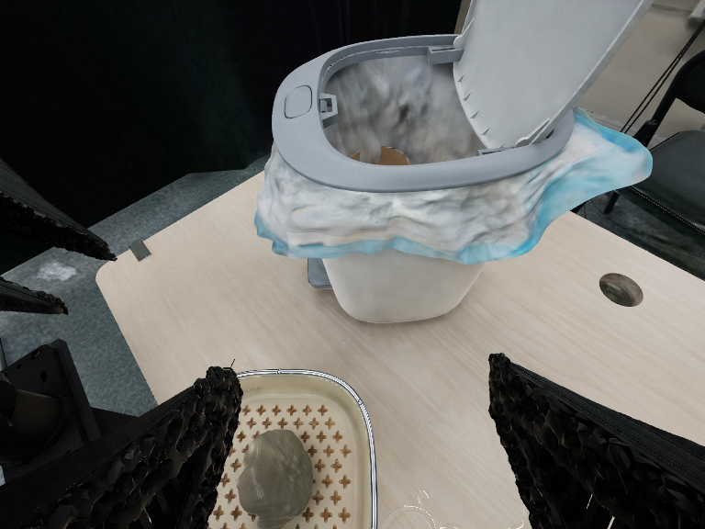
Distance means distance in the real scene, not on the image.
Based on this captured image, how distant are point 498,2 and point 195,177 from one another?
1636mm

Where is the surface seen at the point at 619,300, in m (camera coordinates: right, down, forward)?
(0.897, 0.122, 1.031)

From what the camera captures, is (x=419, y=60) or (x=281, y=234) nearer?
(x=281, y=234)

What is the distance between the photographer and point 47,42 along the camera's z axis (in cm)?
99.9

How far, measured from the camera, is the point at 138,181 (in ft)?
4.741

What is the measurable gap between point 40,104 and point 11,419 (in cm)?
130.8

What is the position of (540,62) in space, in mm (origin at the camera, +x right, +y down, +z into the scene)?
(113, -121, 184)

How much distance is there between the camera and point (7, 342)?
1.129m

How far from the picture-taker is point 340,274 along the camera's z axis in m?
0.301

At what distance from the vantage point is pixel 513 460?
0.272 feet

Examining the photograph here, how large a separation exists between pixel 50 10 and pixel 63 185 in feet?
2.002

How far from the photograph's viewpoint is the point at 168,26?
1073 mm

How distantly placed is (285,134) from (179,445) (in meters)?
0.194

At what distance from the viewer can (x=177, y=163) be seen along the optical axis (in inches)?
59.90

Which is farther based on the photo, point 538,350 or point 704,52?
point 704,52

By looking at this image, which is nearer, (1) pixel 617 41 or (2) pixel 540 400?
(2) pixel 540 400

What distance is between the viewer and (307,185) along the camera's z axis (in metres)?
0.200
